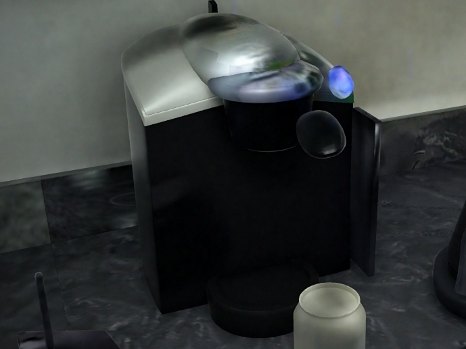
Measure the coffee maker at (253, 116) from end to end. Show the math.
Real size ≈ 30.8 cm
Opposite edges: (243, 16), (269, 267)
Size in the image = √((269 - 243)² + (267 - 16)²) = 252 px
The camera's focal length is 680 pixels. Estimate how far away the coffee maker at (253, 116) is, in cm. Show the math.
Depth = focal length × real size / size in the image = 680 × 30.8 / 252 = 83.1 cm
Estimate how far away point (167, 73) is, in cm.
74.6
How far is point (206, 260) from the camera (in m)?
0.805
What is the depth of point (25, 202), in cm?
93.0
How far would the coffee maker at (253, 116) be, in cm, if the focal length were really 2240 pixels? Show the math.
Depth = focal length × real size / size in the image = 2240 × 30.8 / 252 = 273.8 cm
